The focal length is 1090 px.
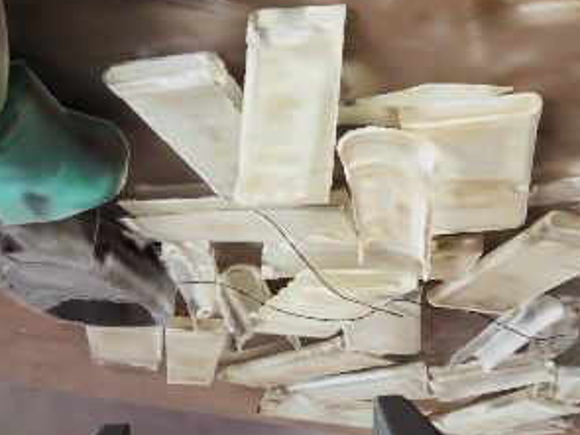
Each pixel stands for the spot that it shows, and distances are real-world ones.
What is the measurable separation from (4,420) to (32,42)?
0.779ft

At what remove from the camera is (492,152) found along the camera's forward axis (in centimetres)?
14.7

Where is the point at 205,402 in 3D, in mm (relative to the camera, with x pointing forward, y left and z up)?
(290, 23, -49)

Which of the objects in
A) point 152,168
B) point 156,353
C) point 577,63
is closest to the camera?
point 577,63

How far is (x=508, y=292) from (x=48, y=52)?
9.3 centimetres

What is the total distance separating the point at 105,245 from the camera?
18.4 cm

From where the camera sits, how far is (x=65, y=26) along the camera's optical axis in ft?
0.444

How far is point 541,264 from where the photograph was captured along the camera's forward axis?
179mm

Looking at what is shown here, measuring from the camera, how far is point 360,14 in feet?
0.421

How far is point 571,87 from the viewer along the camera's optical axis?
0.139 metres

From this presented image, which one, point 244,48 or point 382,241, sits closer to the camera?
point 244,48

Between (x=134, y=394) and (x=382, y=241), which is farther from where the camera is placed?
(x=134, y=394)

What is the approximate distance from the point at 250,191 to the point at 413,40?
3.4cm

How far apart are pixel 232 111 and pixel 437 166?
0.091 ft

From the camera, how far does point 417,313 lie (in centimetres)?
20.6

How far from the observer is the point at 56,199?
14.7 cm

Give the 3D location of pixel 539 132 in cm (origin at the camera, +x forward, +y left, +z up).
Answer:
(15.0, -3.4, 1.2)

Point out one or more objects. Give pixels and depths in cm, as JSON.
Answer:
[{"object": "slot insulator", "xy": [301, 93], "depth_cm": 13.4}]
